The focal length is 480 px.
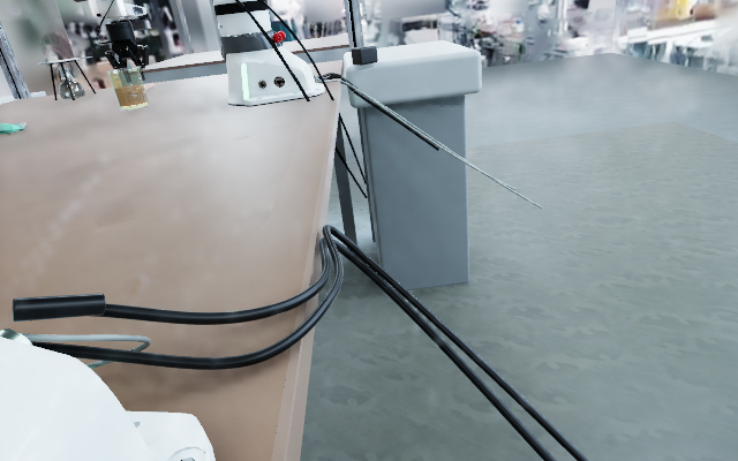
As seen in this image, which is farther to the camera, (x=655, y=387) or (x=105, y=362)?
(x=655, y=387)

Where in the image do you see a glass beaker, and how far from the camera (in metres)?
[122,87], 1.142 metres

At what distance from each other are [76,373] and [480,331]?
1405mm

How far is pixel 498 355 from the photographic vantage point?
1.36 m

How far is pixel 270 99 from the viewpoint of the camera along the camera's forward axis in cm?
103.7

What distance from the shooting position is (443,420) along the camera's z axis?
117.9 cm

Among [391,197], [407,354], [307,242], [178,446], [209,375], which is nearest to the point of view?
[178,446]

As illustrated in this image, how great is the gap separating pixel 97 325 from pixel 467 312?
1.36m

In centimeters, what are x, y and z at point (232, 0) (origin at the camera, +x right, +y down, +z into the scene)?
(-28.0, -47.1, 98.0)

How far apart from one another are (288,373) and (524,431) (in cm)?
20.4

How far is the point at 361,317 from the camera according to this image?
1.60 metres

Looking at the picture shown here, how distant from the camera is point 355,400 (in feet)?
4.17

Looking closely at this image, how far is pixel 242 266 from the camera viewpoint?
37.1 cm

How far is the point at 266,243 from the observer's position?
15.91 inches

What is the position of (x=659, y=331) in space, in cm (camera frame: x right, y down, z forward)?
(83.7, 29.1, 138.2)

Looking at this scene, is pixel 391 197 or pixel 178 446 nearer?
pixel 178 446

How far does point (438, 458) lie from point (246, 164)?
2.687 feet

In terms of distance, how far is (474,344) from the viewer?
1420mm
